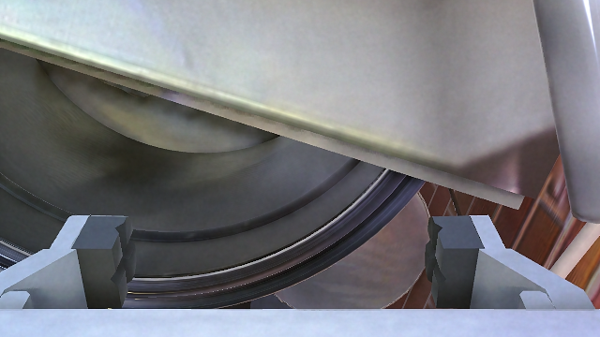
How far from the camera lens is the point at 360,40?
0.436m

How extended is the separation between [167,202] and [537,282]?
23.58 inches

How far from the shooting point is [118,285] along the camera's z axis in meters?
0.152

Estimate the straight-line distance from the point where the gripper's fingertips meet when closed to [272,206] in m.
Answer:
0.472

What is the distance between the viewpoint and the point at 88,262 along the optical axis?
148 millimetres

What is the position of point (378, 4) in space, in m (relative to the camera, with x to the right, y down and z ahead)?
(0.053, -0.111, 0.428)

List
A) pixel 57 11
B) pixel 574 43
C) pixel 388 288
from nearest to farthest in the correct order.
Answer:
1. pixel 574 43
2. pixel 57 11
3. pixel 388 288

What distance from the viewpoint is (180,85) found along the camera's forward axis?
44.5 centimetres

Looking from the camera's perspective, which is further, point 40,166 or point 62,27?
point 40,166

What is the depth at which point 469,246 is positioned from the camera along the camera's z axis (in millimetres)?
147

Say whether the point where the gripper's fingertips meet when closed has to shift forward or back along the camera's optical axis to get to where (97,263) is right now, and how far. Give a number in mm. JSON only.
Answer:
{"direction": "back", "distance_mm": 19}

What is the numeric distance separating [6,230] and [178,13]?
26.3 centimetres

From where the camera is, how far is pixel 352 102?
1.480 ft

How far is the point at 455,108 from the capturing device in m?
0.453

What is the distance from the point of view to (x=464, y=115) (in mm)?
455

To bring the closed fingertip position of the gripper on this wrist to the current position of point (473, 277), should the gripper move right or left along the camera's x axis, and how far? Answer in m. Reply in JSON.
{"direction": "right", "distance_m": 0.046}

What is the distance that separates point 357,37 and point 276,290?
22.5 centimetres

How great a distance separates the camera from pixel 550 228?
1.998 feet

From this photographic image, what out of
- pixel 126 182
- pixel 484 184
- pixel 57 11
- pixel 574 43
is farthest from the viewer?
pixel 126 182

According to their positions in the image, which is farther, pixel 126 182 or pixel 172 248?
pixel 126 182

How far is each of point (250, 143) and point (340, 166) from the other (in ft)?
0.882

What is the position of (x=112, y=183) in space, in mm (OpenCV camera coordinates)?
(-210, 17, 714)

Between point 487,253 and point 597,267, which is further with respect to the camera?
point 597,267

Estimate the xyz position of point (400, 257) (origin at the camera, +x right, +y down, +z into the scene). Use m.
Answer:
(0.155, 0.138, 0.980)

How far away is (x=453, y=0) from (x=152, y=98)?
508 millimetres

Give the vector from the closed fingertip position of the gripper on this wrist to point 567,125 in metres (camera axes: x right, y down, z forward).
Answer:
(0.114, -0.035, 0.092)

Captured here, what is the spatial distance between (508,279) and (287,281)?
0.403 metres
